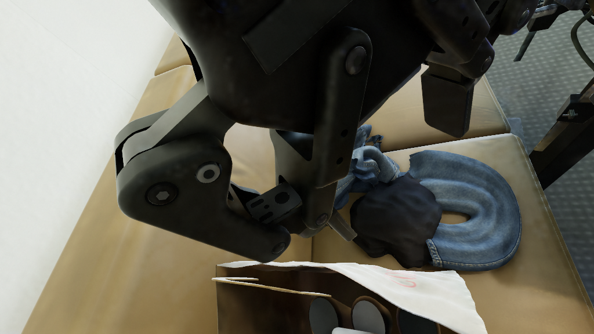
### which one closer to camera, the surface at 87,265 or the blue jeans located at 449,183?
The surface at 87,265

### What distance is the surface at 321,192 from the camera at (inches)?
3.2 inches

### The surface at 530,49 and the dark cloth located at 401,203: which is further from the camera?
The surface at 530,49

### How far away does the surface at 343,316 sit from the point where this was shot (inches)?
13.4 inches

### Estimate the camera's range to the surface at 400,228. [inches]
19.8 inches

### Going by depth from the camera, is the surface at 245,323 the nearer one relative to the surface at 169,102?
Yes

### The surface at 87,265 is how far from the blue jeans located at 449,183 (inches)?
24.9 inches

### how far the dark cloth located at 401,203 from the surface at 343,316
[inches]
10.6 inches

